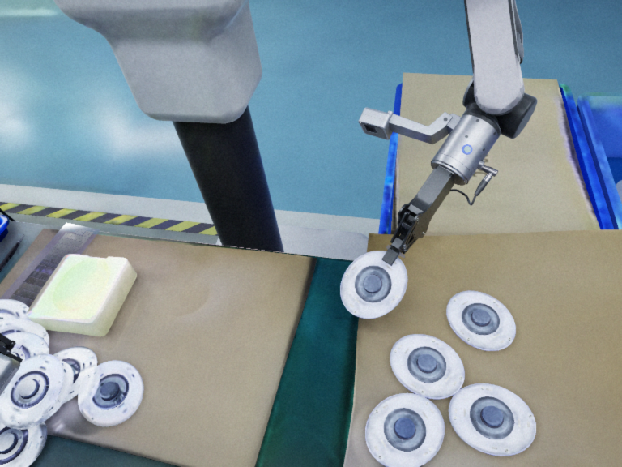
Identify whichever of the white disc at x=375, y=285 and the pale rectangular block at x=75, y=285 lies farther from the camera.
=> The farther one is the pale rectangular block.
Estimate the distance between the camera and the brown cardboard mat at x=194, y=315.
=> I'd estimate 699 mm.
Distance of the surface at x=232, y=169 from camera < 500 mm?
=> No.
I need to know which of the surface at x=207, y=100 and the surface at x=584, y=167 is farther from the camera.
=> The surface at x=584, y=167 is further.
Depth ordering question: the surface at x=361, y=248 in front of the surface at x=25, y=435 relative to the camera?
=> No.
I'd like to know the distance between the brown cardboard mat at x=194, y=315 and the pale rectangular block at x=75, y=285.
=> roughly 209 mm
What's the depth to the surface at x=304, y=140?
=> Its depth is about 2112 mm.
